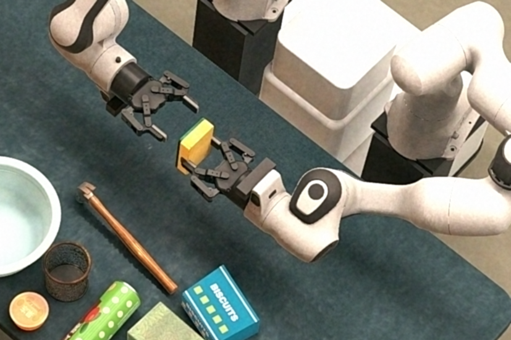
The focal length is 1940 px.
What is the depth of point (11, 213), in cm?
399.3
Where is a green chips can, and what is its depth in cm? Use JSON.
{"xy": [128, 298], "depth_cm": 385.2}
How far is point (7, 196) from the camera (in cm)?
399.5
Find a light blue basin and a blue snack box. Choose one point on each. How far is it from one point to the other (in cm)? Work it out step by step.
Light blue basin: at (1, 228), depth ≈ 397.6 cm
Blue snack box: at (239, 323), depth ≈ 385.7 cm
Difference in the image plane ≈ 52.0 cm
Depth difference = 397.6 - 385.7 = 11.9 cm
Total distance = √(difference in the image plane² + depth difference²) = √(52.0² + 11.9²) = 53.3 cm
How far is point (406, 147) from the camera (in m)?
4.09
